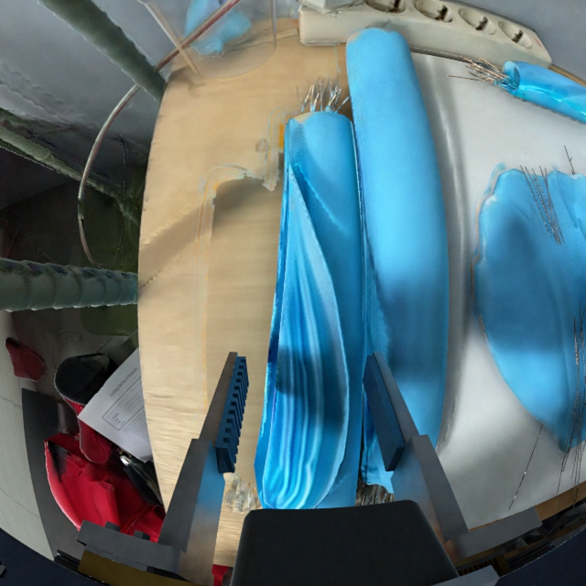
What vertical offset, in the gripper frame, lies between the short blue roll at column 551, row 90 and the gripper's approach axis (inches)? Just the number. Use signs: + is down.
-7.0
For alignment with the short blue roll at column 551, row 90, what lateral step should the arm take (inches)? Just the number. Count right as positive.
8.2
how far to the spot at pixel column 547, row 345 from the fingertips
(in inches) Just the number.
6.4
